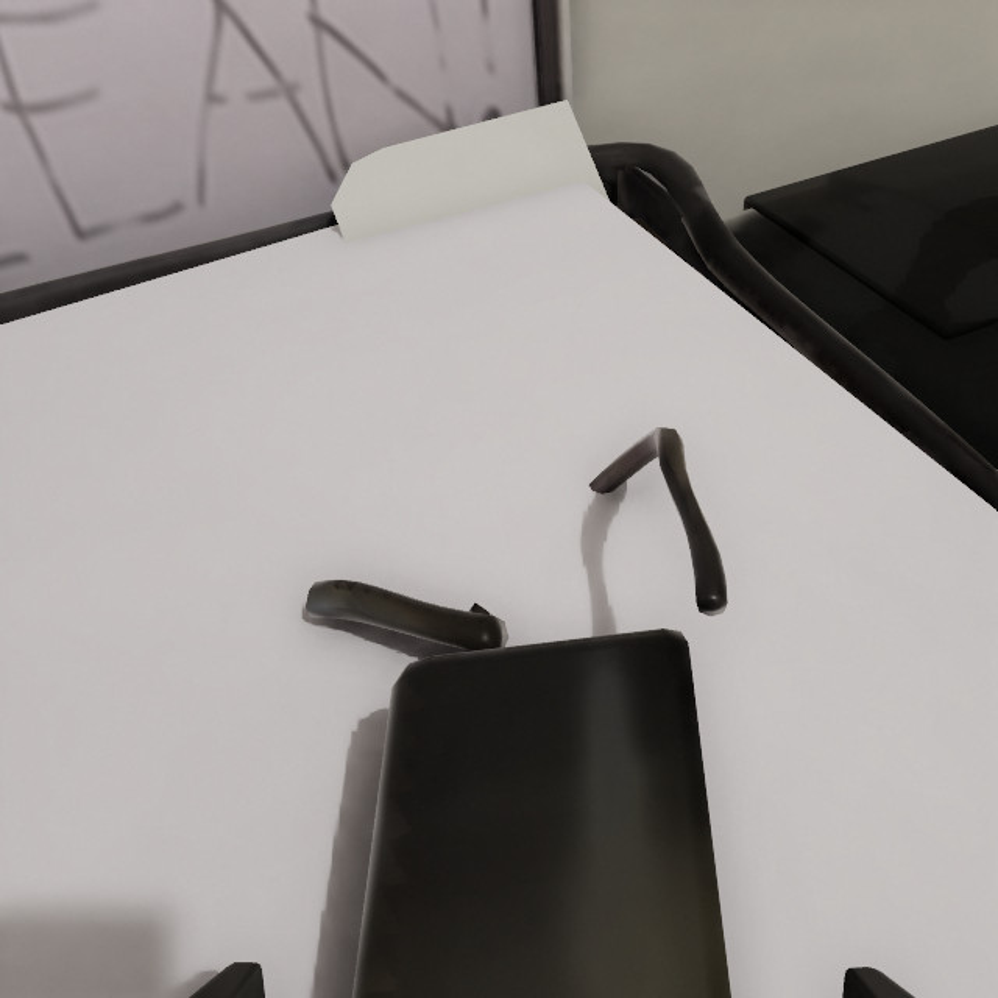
L/R of pixel x=384, y=543 w.r.t. gripper ... left
gripper line-up move for pixel x=428, y=178 ... 3 centimeters to the left / 9 centimeters up
lateral correction for pixel x=42, y=139 ... left
fingers to the rectangular block forward along the gripper's axis ... 3 centimeters
pixel x=384, y=543 ahead of fingertips along the gripper's axis ... 9 centimeters
